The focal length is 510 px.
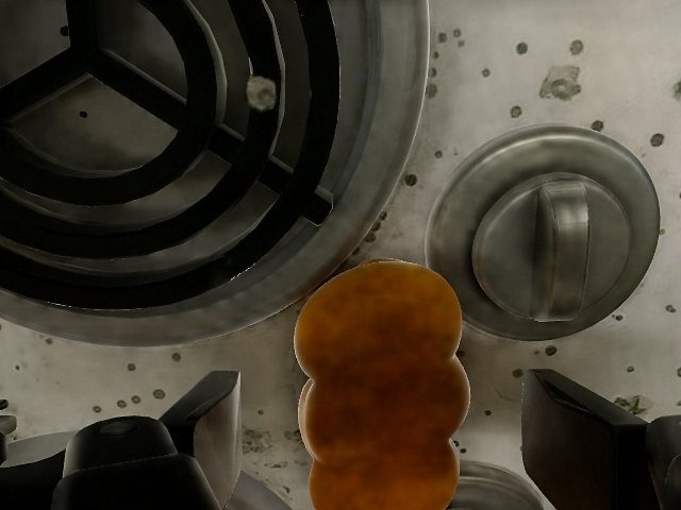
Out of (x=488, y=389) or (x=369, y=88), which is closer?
(x=369, y=88)

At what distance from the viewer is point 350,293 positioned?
0.340ft

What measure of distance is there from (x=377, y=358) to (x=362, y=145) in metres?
0.044

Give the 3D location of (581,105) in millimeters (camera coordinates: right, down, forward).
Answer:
(53, -33, 113)

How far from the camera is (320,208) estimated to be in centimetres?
10.3

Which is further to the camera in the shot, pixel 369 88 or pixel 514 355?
pixel 514 355

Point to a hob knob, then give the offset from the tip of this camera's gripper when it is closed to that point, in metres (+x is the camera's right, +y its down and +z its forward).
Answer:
[543,266], offset (0.034, -0.032, -0.007)

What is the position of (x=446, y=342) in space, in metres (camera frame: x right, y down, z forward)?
(0.022, 0.019, 0.108)

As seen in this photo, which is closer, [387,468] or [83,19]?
[83,19]

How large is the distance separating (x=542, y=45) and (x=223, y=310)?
0.091 m

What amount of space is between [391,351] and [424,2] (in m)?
0.069

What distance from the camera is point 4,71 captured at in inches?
4.17

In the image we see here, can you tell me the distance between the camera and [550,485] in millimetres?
95

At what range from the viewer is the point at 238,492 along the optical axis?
0.143 metres

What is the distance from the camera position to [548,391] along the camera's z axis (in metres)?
0.095

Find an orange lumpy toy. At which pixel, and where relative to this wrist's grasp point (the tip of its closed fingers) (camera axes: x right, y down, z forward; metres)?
[358, 441], offset (-0.005, 0.007, -0.002)

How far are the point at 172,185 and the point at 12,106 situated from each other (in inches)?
1.32

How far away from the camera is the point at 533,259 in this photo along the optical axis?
113 millimetres

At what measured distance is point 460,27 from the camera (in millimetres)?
108
